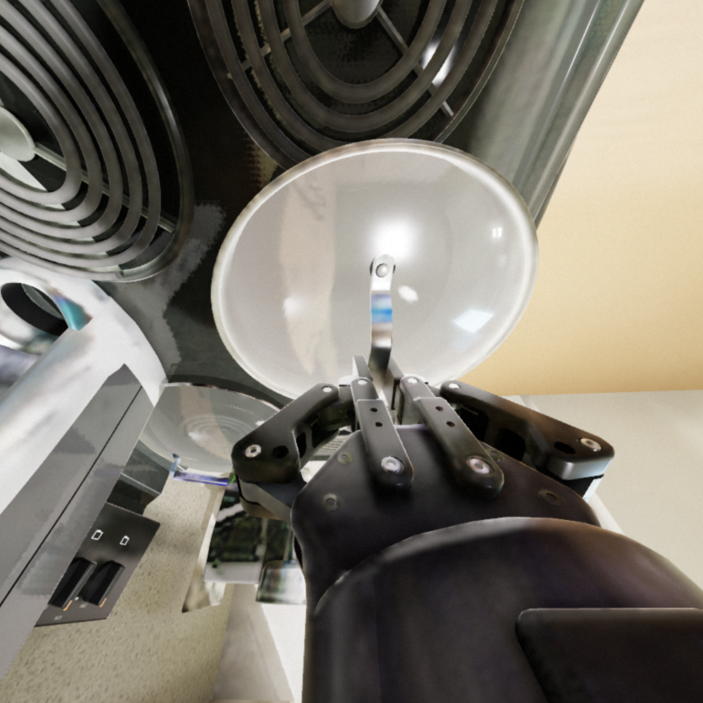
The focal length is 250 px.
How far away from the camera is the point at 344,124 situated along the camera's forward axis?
0.525 ft

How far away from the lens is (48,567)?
0.167 meters

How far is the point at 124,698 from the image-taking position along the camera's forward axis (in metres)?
0.473

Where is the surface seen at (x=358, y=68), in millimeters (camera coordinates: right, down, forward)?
(-2, -171, 155)

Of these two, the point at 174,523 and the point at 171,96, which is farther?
the point at 174,523

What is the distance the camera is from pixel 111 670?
44.8cm

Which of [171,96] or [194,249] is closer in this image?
[171,96]

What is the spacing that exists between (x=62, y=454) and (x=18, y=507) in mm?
40

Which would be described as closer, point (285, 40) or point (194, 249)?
point (285, 40)

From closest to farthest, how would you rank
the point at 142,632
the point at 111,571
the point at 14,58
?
the point at 14,58 → the point at 111,571 → the point at 142,632

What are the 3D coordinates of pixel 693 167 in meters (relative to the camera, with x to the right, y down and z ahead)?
(1.230, -0.676, 1.125)

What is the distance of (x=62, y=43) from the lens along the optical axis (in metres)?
0.116

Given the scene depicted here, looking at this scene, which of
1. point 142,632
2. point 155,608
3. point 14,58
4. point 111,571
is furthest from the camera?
point 155,608

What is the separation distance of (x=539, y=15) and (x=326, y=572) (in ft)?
0.904

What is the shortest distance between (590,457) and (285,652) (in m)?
1.519

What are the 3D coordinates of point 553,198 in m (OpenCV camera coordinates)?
(0.768, -0.608, 1.128)

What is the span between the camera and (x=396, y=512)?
0.218 feet

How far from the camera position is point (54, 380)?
6.81 inches

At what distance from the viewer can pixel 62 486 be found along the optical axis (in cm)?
17.3

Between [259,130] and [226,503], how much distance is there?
2.725ft

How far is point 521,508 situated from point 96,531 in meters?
0.574

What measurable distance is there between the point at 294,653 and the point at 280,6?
65.00 inches

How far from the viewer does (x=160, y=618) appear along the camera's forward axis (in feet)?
1.946
